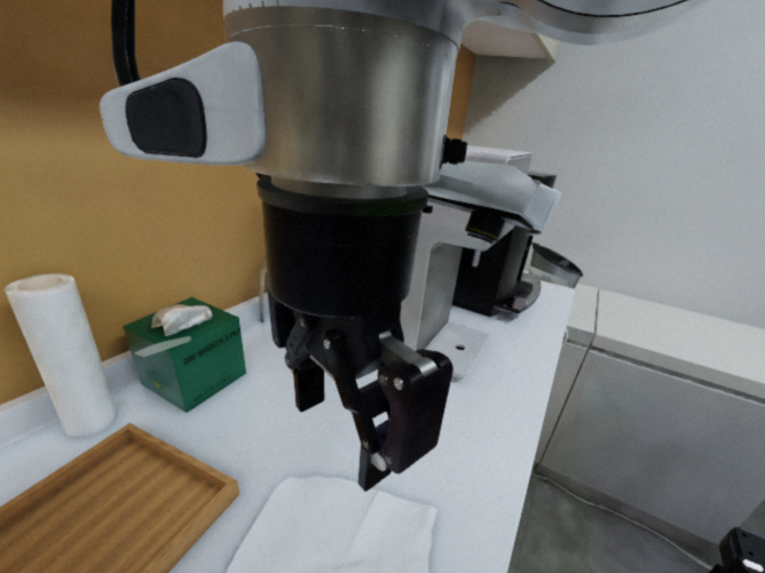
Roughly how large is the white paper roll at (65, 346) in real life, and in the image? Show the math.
Actual size ≈ 22.0 cm
Endpoints: (35, 275), (101, 430)
Size in pixels = √((101 − 35)² + (430 − 275)²) = 168 px
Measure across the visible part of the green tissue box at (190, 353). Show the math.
Actual size ≈ 17.1 cm
Endpoints: (138, 375), (241, 332)
Size in pixels = √((241 − 138)² + (375 − 332)²) = 112 px
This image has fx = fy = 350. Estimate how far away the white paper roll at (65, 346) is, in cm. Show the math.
Depth = focal length × actual size / size in pixels = 350 × 22.0 / 168 = 45.8 cm
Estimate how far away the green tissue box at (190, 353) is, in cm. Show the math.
Depth = focal length × actual size / size in pixels = 350 × 17.1 / 112 = 53.4 cm
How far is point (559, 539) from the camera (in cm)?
126.4
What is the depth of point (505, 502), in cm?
44.5
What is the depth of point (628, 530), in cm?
131.7
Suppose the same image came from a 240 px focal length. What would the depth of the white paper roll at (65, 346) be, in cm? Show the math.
Depth = focal length × actual size / size in pixels = 240 × 22.0 / 168 = 31.4 cm
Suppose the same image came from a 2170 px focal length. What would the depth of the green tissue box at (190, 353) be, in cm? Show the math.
Depth = focal length × actual size / size in pixels = 2170 × 17.1 / 112 = 331.3 cm
